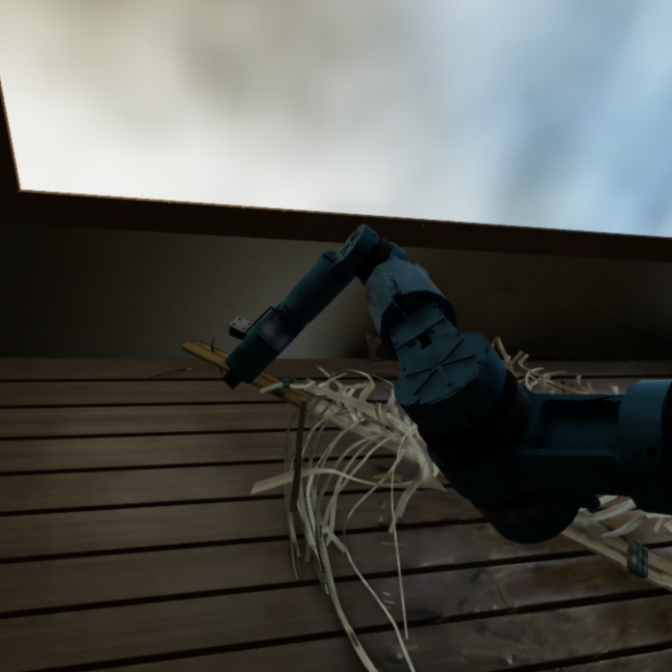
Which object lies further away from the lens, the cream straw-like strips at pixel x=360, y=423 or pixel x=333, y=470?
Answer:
The cream straw-like strips at pixel x=360, y=423 is further away.
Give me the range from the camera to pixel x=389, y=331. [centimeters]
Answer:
It's roughly 44.6cm from the lens.
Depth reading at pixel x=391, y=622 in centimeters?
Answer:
The camera is 57.0cm from pixel x=391, y=622.
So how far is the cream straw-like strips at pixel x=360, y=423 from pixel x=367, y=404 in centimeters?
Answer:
3.0cm
